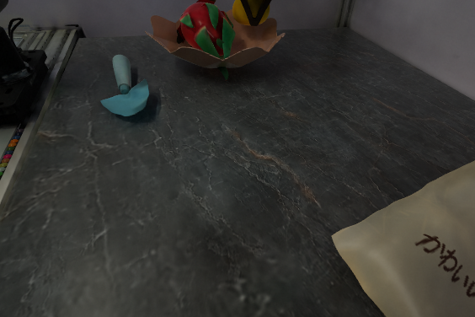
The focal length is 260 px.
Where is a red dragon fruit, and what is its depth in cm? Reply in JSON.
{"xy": [201, 29], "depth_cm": 45.4}
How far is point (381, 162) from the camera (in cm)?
34.0
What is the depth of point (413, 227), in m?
0.185
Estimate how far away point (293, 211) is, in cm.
27.3
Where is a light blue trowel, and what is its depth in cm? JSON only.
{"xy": [129, 104], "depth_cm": 37.3}
